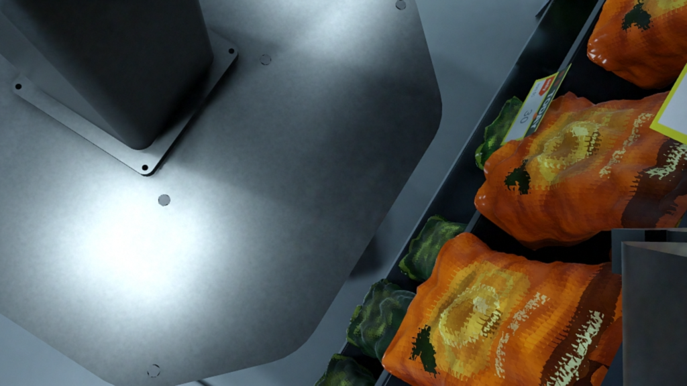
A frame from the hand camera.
nearest pick (the surface at column 251, row 163, the surface at column 663, row 167) = surface at column 663, row 167
depth gap the surface at column 376, row 261 vs the surface at column 237, row 56 (metres) = 0.39
farther object (the surface at column 349, row 200 | the surface at column 422, row 165) = surface at column 422, row 165
camera-to-surface at column 292, row 90 distance (metres) = 0.67
distance from the surface at column 237, row 56 to the surface at column 422, row 165 (metres) = 0.52
estimated 3D distance, the surface at column 376, row 261 to the surface at column 349, row 200 (metres) = 0.42
